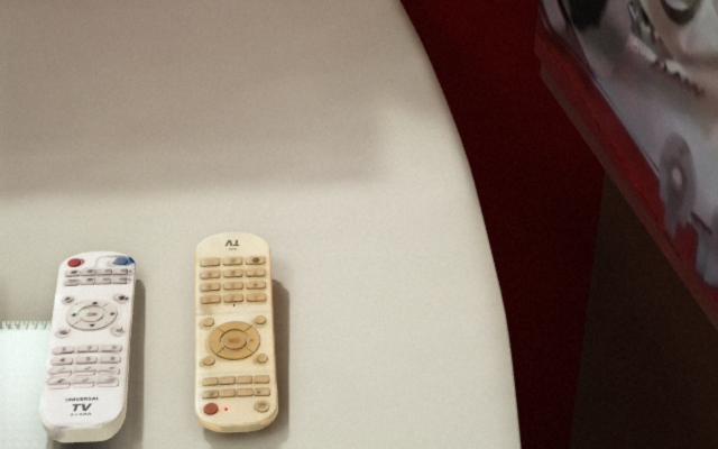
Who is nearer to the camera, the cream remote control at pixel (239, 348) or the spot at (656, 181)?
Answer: cream remote control at pixel (239, 348)
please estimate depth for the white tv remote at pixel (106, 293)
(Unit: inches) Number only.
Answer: 37.0
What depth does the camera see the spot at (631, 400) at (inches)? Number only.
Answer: 59.9
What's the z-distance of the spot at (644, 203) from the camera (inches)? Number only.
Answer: 47.2
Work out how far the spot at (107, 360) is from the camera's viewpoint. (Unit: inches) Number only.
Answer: 35.0
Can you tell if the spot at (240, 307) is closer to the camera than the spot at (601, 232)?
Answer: Yep
